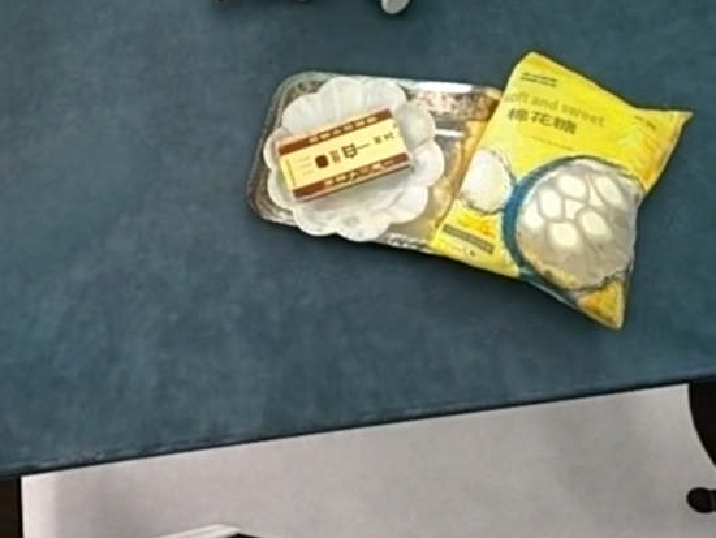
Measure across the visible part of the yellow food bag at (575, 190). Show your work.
Actual span ~ 14.6 cm
Endpoints: (475, 153), (636, 214)
Span in the image = sqrt((636 - 475)**2 + (214 - 153)**2) = 172 px
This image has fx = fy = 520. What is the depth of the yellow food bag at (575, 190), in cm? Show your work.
Distance from the camera = focal length * actual span / span in the image = 520 * 14.6 / 172 = 44.1 cm
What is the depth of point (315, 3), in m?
0.60
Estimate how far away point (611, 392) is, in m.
0.46
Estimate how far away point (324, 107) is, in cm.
53.7
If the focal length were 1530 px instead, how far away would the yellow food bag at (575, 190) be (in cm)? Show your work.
Distance from the camera = focal length * actual span / span in the image = 1530 * 14.6 / 172 = 129.9 cm
